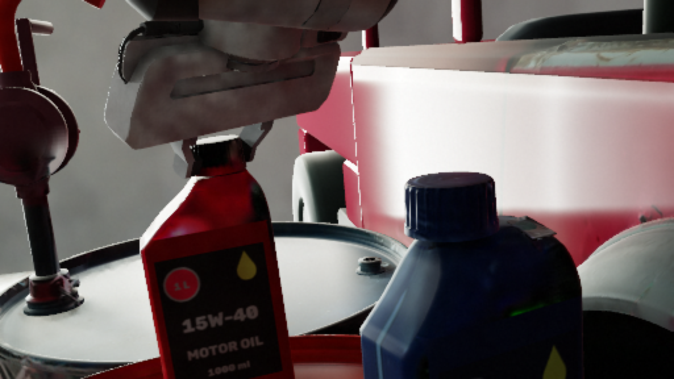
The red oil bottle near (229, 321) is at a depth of 60.3 centimeters.
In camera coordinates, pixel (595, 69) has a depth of 77.2 centimeters.
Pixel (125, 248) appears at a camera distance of 120.9 centimeters.
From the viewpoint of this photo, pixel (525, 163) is 95.7 centimeters away.
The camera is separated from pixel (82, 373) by 73.2 centimeters.
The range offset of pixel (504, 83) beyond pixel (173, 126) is 48.1 centimeters.
